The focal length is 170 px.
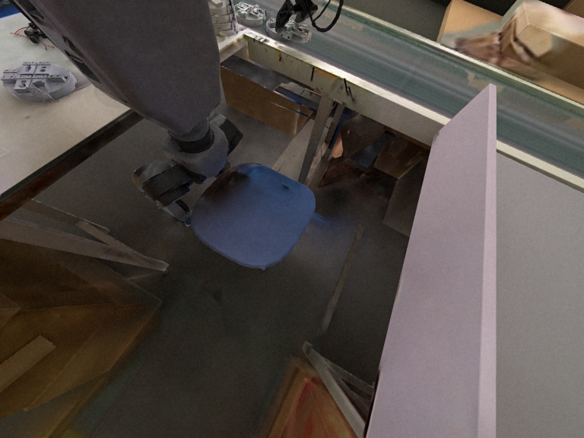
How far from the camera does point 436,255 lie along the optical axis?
0.931 ft

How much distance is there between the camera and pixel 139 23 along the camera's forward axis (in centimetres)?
20.2

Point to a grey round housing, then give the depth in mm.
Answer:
[35,72], 350 mm

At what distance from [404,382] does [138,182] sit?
0.647 m

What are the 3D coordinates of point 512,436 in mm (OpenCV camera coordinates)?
(307, 304, 243)

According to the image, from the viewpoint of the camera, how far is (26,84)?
336mm

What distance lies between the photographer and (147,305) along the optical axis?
78.8cm

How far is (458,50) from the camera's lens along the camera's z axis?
0.688m

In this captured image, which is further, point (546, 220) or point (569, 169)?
point (569, 169)

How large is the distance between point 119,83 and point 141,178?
258mm

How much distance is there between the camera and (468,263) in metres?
0.230

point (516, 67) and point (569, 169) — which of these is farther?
point (516, 67)

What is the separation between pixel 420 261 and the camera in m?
0.312

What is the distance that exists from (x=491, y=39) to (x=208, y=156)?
132.7cm

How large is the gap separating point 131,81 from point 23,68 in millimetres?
373

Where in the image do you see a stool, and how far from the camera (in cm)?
(266,228), 63.5 cm

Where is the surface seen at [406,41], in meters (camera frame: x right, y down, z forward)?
(0.451, -0.700, 0.687)

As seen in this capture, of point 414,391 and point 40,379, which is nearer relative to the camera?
point 414,391

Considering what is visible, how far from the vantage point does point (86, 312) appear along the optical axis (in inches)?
20.78
